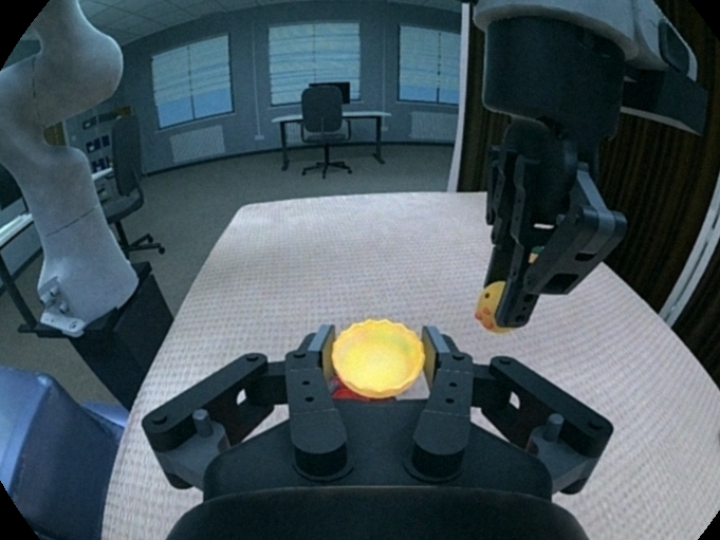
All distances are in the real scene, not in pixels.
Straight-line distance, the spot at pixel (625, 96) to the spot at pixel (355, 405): 21 centimetres.
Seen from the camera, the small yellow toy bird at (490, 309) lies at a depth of 18 centimetres.
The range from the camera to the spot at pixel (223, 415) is 8 centimetres.
